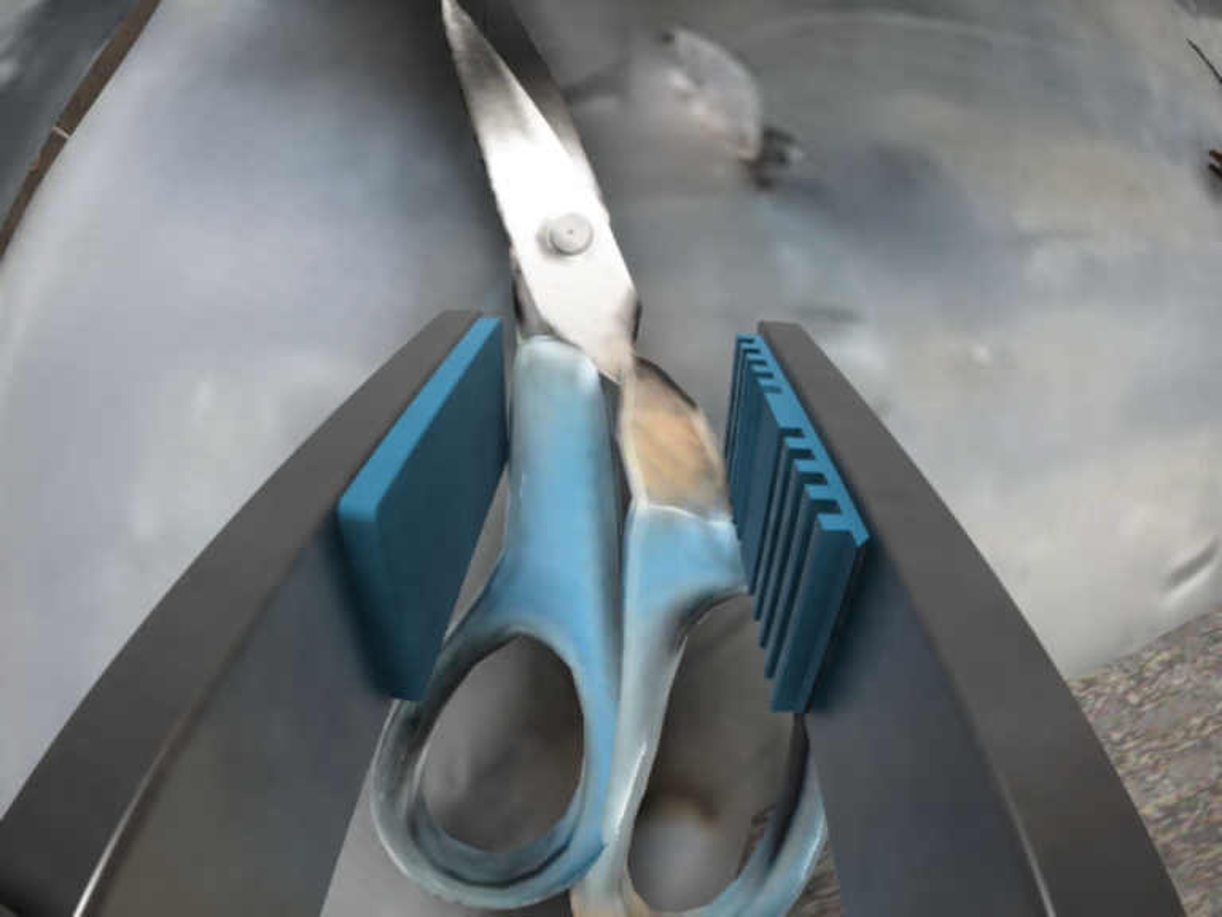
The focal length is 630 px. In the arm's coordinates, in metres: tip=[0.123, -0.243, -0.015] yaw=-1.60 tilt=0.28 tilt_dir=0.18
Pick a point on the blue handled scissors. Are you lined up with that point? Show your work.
Blue handled scissors: at (556, 214)
Spot straight below the gripper: (629, 374)
Gap right in the picture ~ -0.011 m
Gap up in the picture ~ 0.026 m
Picture right, in the arm's axes = (cos(yaw), sin(yaw)) = (cos(-1.60), sin(-1.60)) = (-0.029, -1.000)
Picture up, in the arm's axes = (-sin(yaw), cos(yaw)) = (1.000, -0.029)
Move = gap right * picture right + gap up * picture up = -0.011 * (-0.029, -1.000) + 0.026 * (1.000, -0.029) = (0.026, 0.010) m
Goal = tip + move = (0.123, -0.243) + (0.026, 0.010) = (0.149, -0.233) m
Length of the move = sqrt(0.026**2 + 0.010**2) = 0.028 m
Lined up (within 0.02 m)? 0.028 >= 0.02, so no
